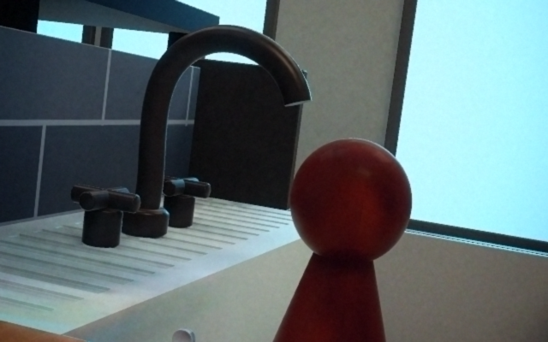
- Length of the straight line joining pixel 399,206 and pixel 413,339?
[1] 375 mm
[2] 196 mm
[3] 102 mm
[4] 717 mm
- [1]
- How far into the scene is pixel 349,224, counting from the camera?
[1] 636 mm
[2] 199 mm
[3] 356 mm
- [2]
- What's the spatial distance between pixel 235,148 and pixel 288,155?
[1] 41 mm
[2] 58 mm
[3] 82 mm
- [1]
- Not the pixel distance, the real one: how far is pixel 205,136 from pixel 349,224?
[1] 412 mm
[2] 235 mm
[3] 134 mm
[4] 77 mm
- [1]
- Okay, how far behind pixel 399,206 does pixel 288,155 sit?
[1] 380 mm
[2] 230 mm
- [1]
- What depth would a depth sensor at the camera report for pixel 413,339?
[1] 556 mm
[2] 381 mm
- [1]
